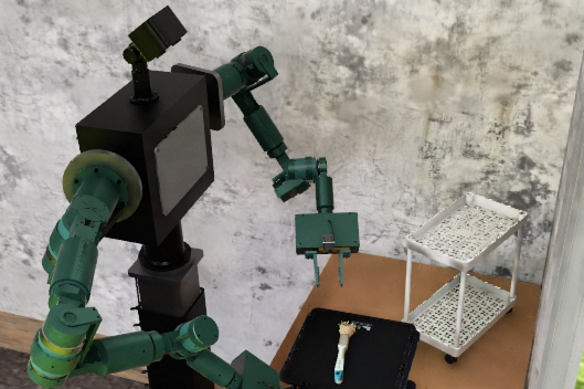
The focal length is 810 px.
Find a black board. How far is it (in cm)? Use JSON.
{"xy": [389, 347], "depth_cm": 183.5}
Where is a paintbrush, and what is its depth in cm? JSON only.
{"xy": [338, 378], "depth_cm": 175.1}
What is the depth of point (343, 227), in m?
1.930
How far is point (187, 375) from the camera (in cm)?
215.5
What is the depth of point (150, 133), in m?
1.698
